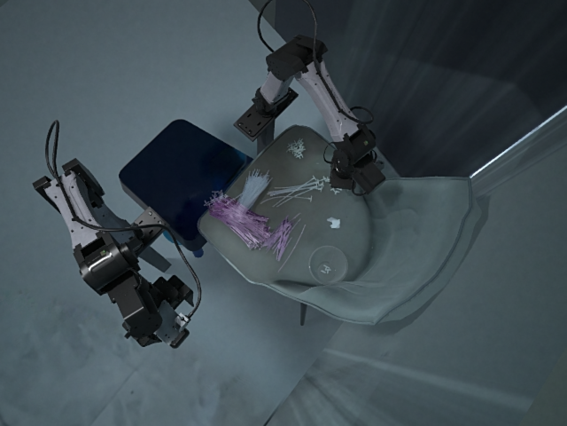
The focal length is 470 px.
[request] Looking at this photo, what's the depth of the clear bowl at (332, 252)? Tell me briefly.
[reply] Approximately 1.32 meters.
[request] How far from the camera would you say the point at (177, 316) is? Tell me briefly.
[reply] Looks like 0.86 meters.
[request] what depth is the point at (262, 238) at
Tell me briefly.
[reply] Maybe 1.33 meters.
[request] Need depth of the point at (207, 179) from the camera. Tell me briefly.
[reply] About 1.48 meters.
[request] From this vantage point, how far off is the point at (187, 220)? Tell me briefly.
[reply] Its depth is about 1.45 meters.
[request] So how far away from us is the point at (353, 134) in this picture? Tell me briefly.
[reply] Its depth is about 1.05 meters.
